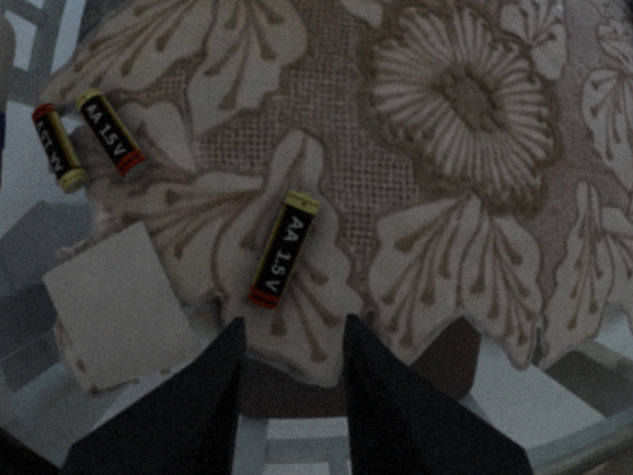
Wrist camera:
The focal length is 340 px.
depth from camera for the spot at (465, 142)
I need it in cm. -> 14.9 cm
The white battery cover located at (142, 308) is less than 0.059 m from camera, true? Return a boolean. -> False
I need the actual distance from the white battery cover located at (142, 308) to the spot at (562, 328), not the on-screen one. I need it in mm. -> 234 mm
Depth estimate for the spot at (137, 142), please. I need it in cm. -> 13.7 cm
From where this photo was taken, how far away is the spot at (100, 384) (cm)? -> 14.4 cm
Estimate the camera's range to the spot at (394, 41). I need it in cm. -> 14.2 cm
